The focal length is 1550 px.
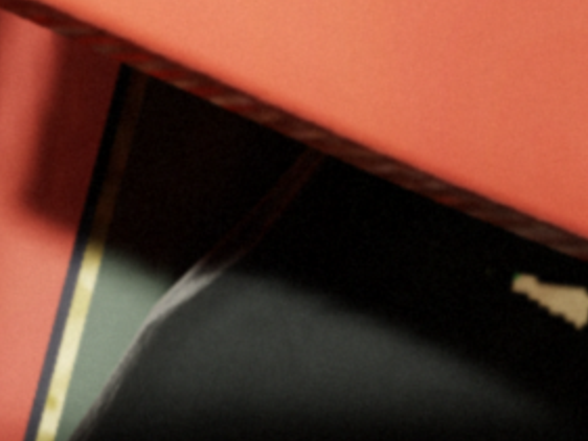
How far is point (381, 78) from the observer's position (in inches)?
4.25

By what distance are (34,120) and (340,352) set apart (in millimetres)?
62

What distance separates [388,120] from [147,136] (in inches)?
4.05

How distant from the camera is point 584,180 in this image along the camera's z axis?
0.106 metres

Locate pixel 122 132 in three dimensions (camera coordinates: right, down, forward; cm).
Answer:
(-2.3, -1.2, 21.1)

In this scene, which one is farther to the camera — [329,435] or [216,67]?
[329,435]

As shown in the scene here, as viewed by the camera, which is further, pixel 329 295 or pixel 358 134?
pixel 329 295

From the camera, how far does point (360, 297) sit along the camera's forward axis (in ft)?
0.546

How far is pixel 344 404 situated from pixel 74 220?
59 millimetres

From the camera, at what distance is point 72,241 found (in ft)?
0.692

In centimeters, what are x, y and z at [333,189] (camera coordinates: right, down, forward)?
(0.4, -0.3, 17.0)

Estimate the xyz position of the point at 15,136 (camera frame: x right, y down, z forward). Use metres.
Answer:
(-0.036, -0.011, 0.205)

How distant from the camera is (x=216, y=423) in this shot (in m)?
0.171

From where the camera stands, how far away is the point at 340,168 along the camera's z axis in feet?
0.557

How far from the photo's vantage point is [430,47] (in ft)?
0.347

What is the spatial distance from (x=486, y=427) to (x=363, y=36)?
69mm

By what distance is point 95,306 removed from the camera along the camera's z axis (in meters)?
0.213

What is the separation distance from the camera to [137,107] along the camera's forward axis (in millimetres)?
211
